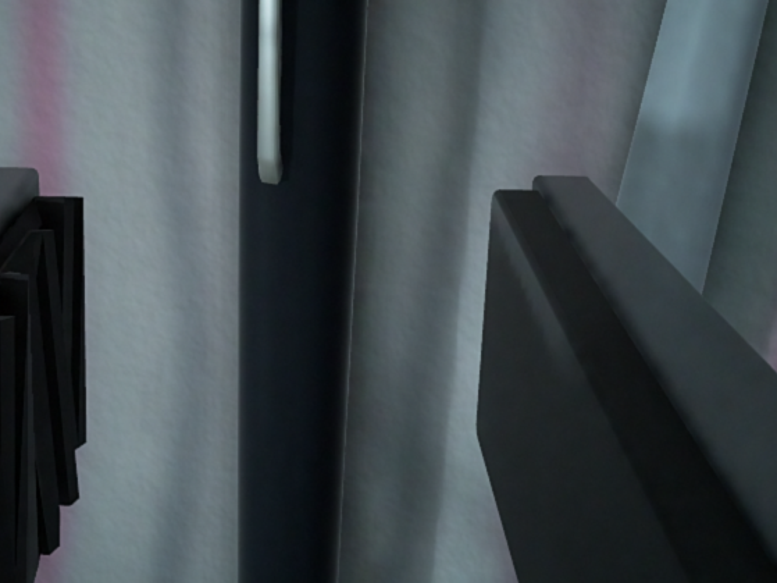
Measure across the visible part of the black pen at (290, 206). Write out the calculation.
Actual size ≈ 1.2 cm
Edges: (237, 206), (358, 207)
Size in the image = √((358 - 237)² + (207 - 206)²) = 121 px
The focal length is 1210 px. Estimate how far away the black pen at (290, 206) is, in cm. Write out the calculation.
Distance = focal length × actual size / size in the image = 1210 × 1.2 / 121 = 12.0 cm
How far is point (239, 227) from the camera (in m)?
0.124
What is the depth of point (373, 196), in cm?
13.2
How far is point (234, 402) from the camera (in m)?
0.139
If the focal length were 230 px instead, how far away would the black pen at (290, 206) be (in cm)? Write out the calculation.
Distance = focal length × actual size / size in the image = 230 × 1.2 / 121 = 2.3 cm
